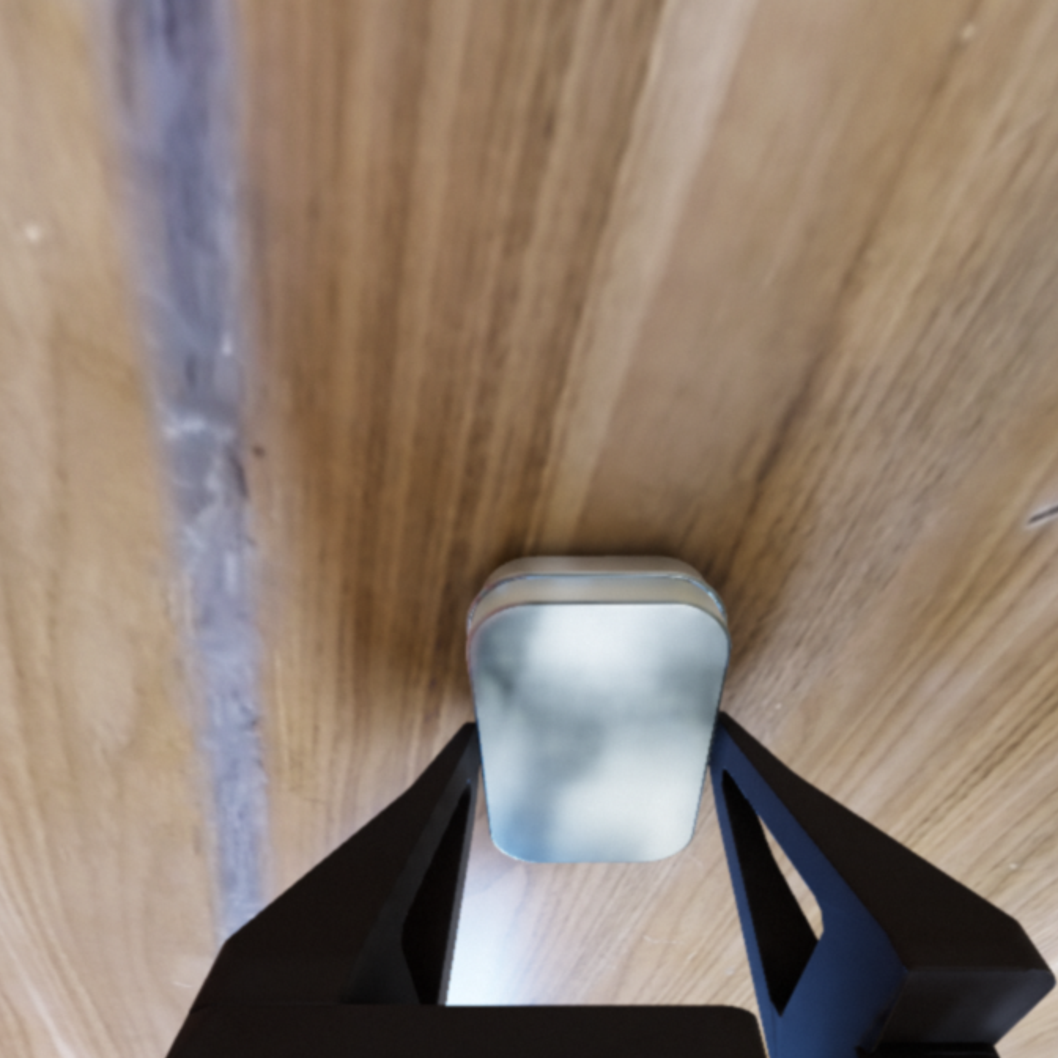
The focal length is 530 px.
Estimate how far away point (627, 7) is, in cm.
8.1
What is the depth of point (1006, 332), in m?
0.105
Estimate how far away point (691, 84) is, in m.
0.086
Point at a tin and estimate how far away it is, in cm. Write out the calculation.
Pixel: (589, 673)
Endpoints: (473, 709), (719, 709)
Span in pixels = 719 - 473 = 246 px
Real span ≈ 5.9 cm
Depth = focal length · real span / span in pixels = 530 · 5.9 / 246 = 12.7 cm
